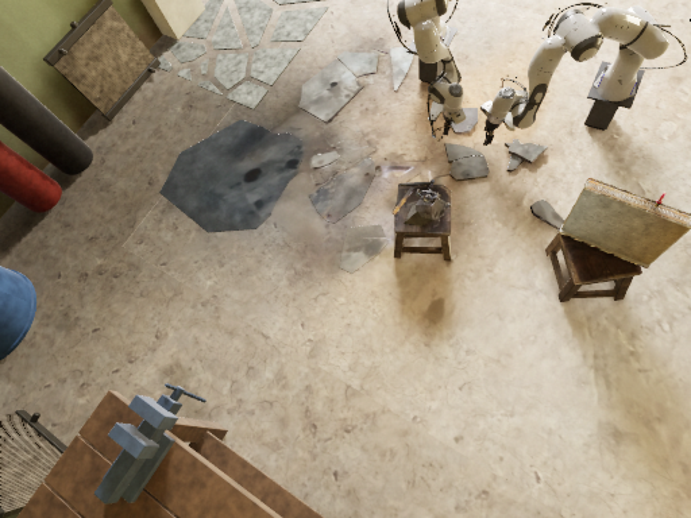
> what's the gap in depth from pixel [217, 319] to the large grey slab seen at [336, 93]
Approximately 0.44 metres
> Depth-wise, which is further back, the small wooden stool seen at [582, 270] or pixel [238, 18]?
Pixel [238, 18]
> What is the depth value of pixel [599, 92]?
Approximately 2.24 metres
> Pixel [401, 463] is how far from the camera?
Approximately 2.02 metres
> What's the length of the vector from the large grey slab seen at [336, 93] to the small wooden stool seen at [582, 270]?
Approximately 1.74 metres
